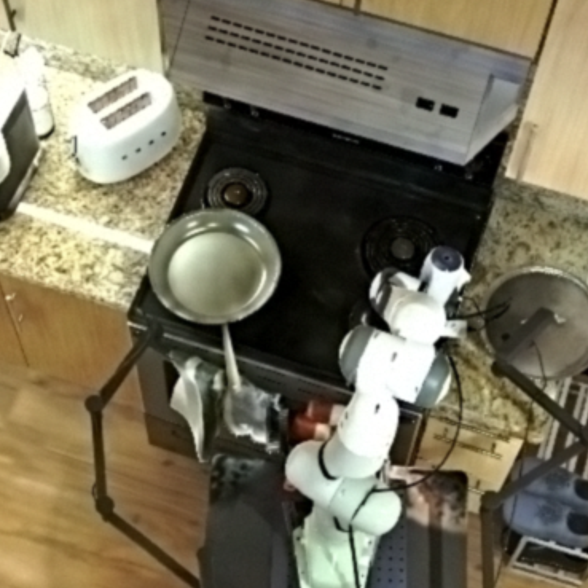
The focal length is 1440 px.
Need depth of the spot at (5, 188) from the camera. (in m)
3.58 m
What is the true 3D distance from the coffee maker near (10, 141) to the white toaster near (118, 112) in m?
0.28 m
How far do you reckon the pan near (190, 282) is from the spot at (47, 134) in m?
0.60 m
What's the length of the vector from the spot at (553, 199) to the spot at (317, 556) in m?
1.14 m
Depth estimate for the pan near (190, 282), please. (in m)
3.50 m
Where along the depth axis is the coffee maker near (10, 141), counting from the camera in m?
3.51 m
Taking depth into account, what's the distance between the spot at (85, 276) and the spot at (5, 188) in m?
0.30 m
